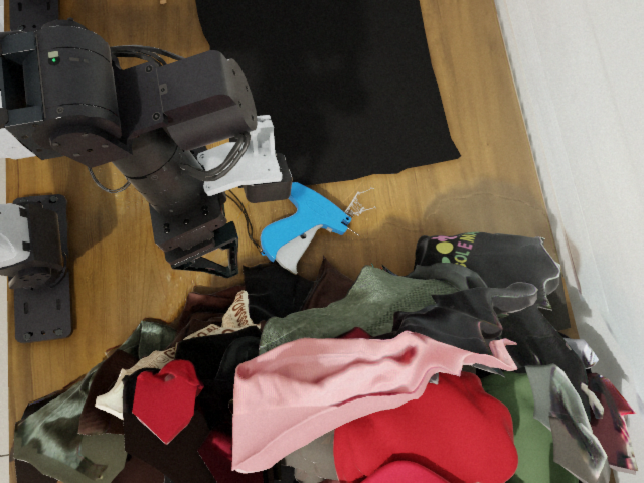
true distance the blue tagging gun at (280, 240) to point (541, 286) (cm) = 35.3
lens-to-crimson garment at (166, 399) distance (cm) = 58.4
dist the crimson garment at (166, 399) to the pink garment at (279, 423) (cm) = 12.0
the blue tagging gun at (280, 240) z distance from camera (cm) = 82.4
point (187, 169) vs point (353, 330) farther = point (353, 330)
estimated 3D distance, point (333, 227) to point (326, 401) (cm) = 34.4
